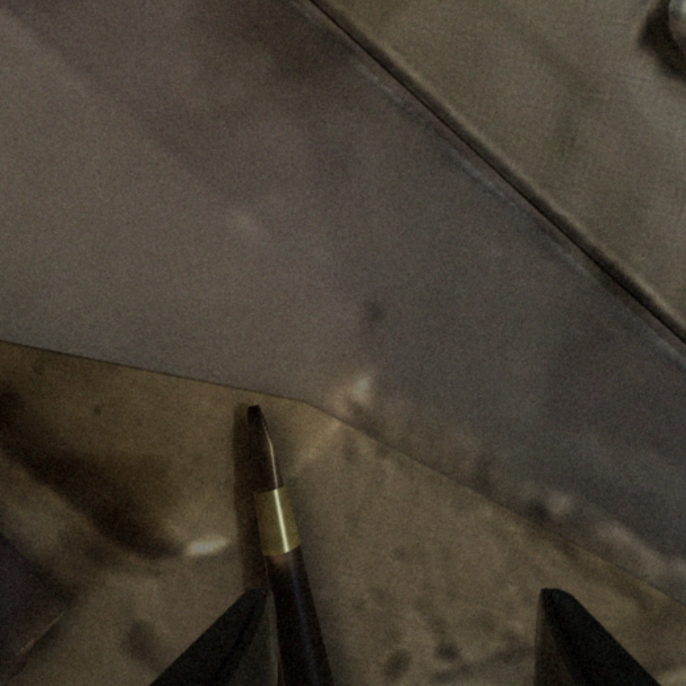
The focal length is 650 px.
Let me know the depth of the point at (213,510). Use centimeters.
17.9 centimeters.
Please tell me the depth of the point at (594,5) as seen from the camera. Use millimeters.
151 millimeters.
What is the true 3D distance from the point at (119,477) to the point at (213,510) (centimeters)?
2.7 centimeters.
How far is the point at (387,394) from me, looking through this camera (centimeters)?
17.2 centimeters.
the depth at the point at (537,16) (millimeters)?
153 millimeters.
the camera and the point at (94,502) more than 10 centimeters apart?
Yes.
